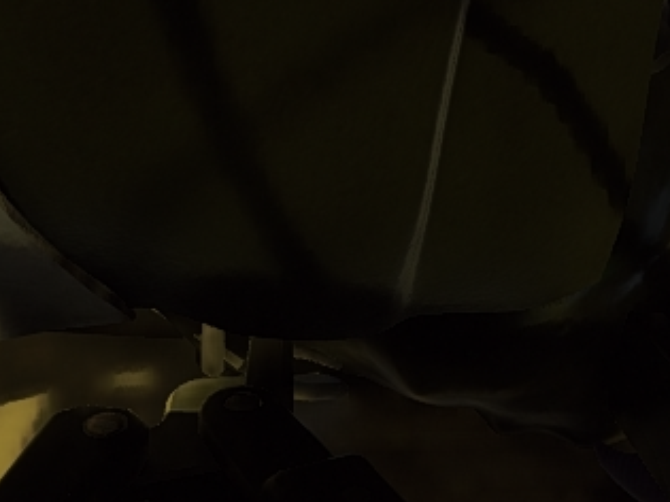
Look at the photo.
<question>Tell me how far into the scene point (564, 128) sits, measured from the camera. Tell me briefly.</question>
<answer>Seen from the camera, point (564, 128) lies at a depth of 13.4 cm.</answer>
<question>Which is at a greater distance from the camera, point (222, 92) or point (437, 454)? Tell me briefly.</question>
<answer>Comparing how far point (222, 92) and point (437, 454) are from the camera, the farther is point (437, 454).</answer>
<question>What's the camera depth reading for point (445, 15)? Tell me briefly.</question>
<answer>The range from the camera to point (445, 15) is 11.0 cm.</answer>
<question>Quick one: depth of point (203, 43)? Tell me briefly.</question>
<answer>The camera is separated from point (203, 43) by 9.6 cm.</answer>
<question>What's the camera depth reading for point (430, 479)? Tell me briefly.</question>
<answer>Looking through the camera, point (430, 479) is about 18.0 cm away.</answer>
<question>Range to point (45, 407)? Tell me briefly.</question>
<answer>The z-distance from the camera to point (45, 407) is 18.8 cm.</answer>
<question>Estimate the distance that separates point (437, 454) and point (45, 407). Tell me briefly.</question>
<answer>The distance of point (437, 454) from point (45, 407) is about 8.6 cm.</answer>
